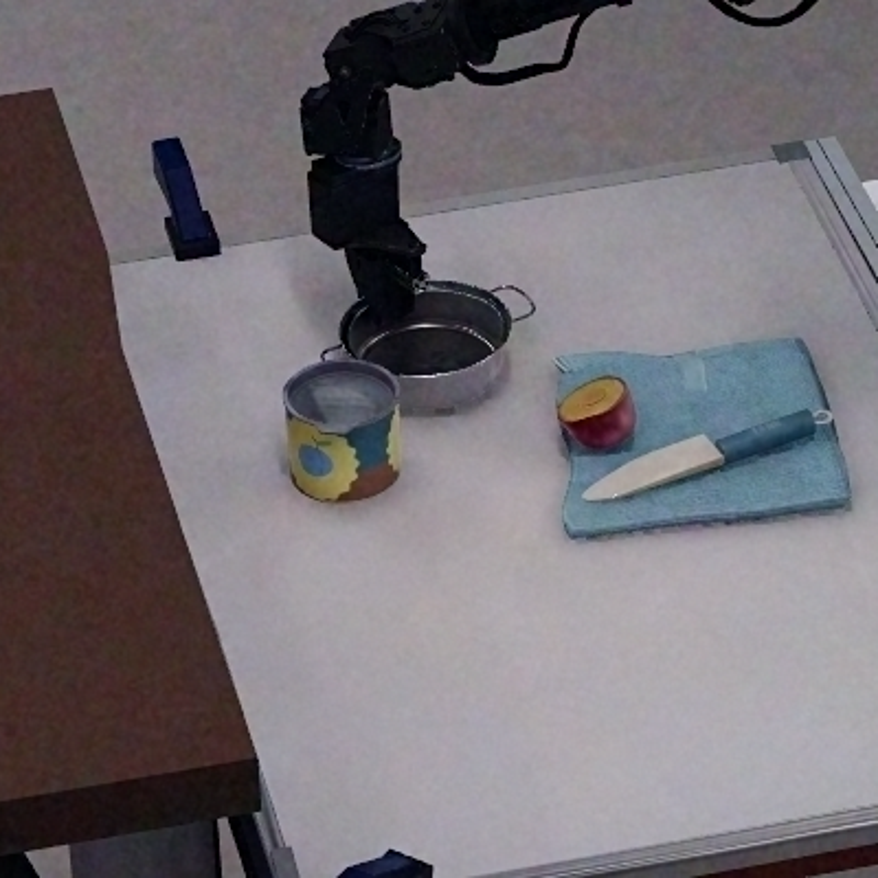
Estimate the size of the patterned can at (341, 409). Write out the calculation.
Actual span ≈ 8.5 cm
Edges: (340, 358), (344, 504)
Span in pixels = √((344 − 340)² + (504 − 358)²) = 146 px
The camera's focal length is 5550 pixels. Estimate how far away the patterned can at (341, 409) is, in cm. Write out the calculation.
Depth = focal length × actual span ÷ span in pixels = 5550 × 8.5 ÷ 146 = 323.1 cm
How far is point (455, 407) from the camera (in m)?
3.177
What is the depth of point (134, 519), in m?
2.915
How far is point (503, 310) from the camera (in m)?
3.199
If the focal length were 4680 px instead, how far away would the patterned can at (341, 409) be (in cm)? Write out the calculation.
Depth = focal length × actual span ÷ span in pixels = 4680 × 8.5 ÷ 146 = 272.5 cm
